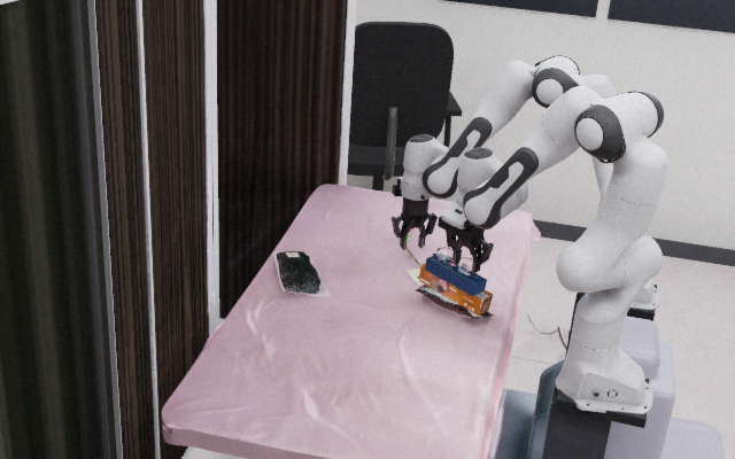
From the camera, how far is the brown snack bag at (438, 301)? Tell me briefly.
Around 2.63 m.
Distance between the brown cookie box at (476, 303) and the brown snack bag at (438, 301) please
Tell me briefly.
That's roughly 0.12 m.
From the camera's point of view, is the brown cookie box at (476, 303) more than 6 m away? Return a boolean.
False
